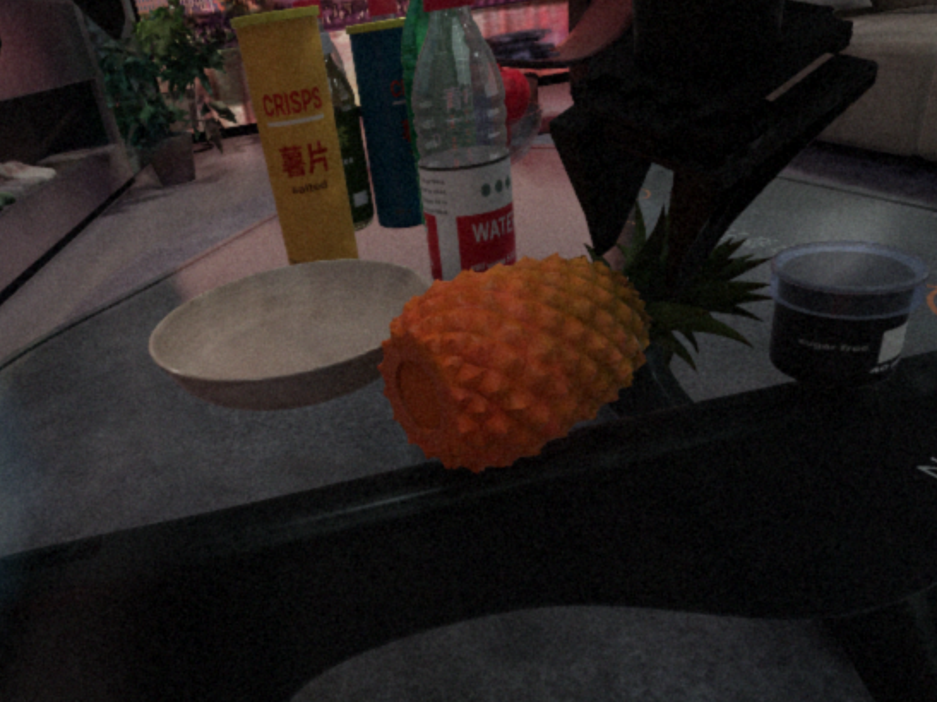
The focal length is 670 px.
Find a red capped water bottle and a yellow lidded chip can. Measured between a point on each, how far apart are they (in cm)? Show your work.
Red capped water bottle: at (456, 95), depth ≈ 41.1 cm
Yellow lidded chip can: at (305, 132), depth ≈ 54.5 cm
Offset in the image plane ≈ 11.4 cm
Depth offset = 54.5 − 41.1 = 13.4 cm
Distance = √(offset in the image plane² + depth offset²) = √(11.4² + 13.4²) = 17.6 cm
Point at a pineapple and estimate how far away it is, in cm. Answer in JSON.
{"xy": [485, 338], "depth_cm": 27.8}
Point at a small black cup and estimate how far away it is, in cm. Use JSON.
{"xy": [843, 346], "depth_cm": 33.6}
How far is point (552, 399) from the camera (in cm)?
28.7
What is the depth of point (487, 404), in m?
0.277
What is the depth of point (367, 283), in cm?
52.0
